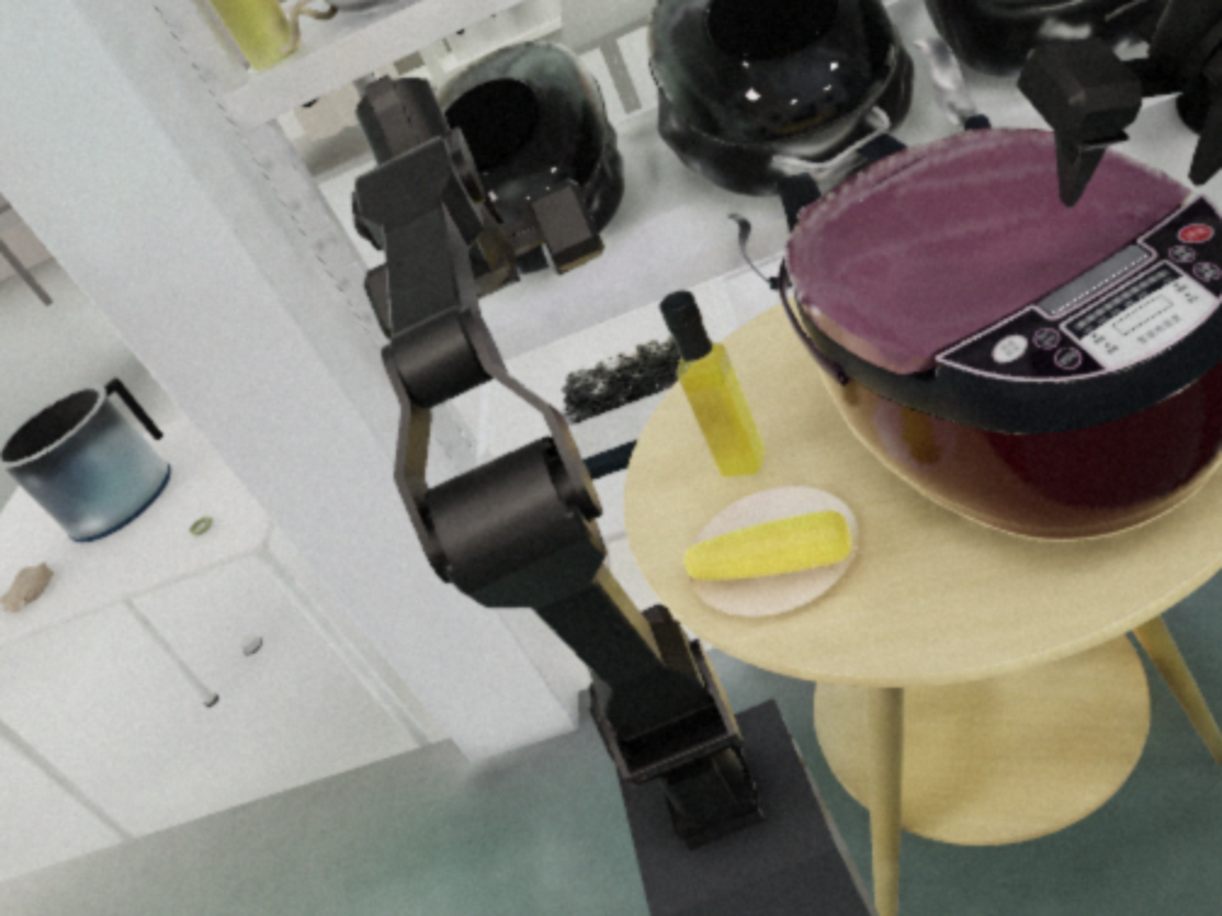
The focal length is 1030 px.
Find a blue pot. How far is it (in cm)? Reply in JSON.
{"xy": [71, 465], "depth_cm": 195.4}
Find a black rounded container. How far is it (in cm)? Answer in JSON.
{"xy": [819, 100], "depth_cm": 131.5}
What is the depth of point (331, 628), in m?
1.971
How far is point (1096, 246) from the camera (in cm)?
70.8
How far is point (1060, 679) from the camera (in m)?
1.225
